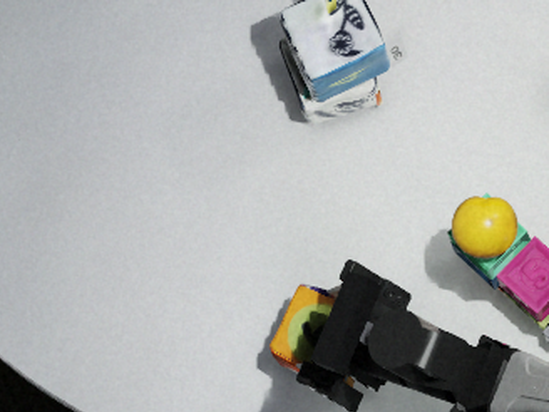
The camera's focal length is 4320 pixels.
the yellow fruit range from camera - 4.03 metres
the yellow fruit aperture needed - 0.06 metres
